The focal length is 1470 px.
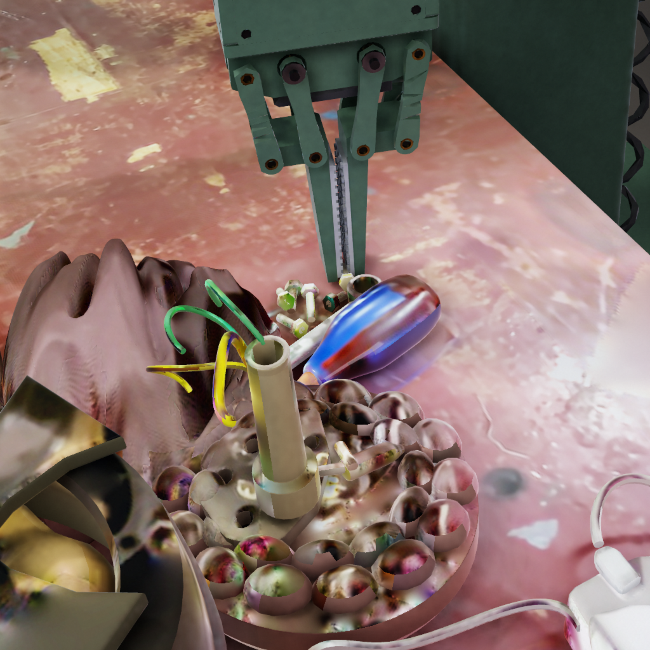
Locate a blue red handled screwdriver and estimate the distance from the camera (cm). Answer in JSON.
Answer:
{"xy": [372, 314], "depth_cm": 66.5}

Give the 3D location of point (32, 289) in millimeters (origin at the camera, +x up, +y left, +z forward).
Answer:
(15, 121, 609)

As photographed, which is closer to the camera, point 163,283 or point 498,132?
point 163,283

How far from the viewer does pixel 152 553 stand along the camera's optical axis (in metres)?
0.399

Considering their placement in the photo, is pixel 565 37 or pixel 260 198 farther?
pixel 565 37

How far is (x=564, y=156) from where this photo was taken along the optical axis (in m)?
0.996

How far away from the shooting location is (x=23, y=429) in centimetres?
42.3

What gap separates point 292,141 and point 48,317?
14.6 centimetres

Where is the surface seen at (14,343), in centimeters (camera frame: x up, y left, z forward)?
(-0.8, 12.7, 60.3)

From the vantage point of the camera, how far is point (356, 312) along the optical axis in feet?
2.187

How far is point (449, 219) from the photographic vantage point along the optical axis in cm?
75.2

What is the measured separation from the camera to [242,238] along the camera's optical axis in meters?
0.750

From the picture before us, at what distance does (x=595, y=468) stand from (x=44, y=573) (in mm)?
284

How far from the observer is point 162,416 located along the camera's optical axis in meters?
0.581

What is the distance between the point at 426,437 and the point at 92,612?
0.235 meters

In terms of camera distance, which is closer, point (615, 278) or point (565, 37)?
point (615, 278)

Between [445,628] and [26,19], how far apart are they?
0.554 m

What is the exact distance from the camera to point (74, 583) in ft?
1.332
